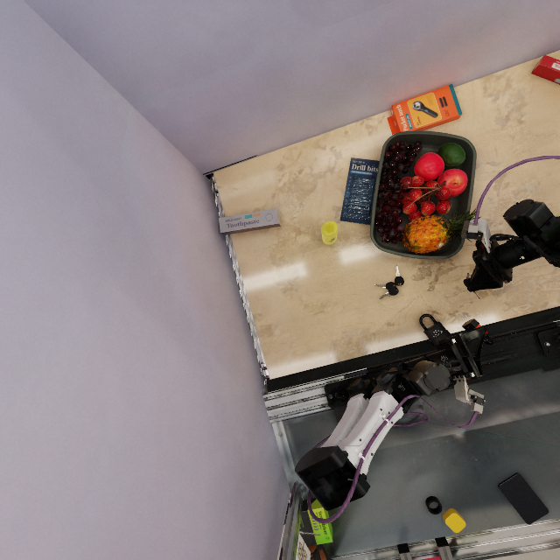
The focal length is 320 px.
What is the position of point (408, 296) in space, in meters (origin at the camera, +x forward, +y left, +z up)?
(0.961, -0.384, -0.049)

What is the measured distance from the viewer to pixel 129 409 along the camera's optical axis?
0.42 m

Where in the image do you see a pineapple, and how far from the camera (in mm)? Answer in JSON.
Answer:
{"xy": [437, 233], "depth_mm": 857}

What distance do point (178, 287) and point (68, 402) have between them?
34.2 centimetres

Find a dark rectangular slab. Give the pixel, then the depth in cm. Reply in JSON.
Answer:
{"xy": [522, 504], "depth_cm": 88.1}

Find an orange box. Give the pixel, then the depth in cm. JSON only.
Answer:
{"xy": [422, 111], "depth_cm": 94.4}

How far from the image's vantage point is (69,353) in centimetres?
35.1

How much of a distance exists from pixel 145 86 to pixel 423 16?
1.910ft

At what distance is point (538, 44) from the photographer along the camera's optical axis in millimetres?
862

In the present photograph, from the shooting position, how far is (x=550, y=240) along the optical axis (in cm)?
61.9

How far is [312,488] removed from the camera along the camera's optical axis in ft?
2.05

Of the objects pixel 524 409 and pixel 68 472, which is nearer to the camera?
pixel 68 472

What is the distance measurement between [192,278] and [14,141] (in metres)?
0.42

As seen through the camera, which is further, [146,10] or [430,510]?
[430,510]

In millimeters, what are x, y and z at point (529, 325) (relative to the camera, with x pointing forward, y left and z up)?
(919, -717, -132)

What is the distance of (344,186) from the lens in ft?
3.28

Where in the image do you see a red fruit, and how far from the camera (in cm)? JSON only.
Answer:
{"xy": [430, 169], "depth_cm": 88.5}

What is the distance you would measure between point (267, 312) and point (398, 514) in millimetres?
704

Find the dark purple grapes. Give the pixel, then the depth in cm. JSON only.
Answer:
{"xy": [395, 153], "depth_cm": 94.5}

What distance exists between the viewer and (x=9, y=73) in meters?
0.38

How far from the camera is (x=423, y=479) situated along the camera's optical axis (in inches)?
36.59

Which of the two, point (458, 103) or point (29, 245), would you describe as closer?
point (29, 245)
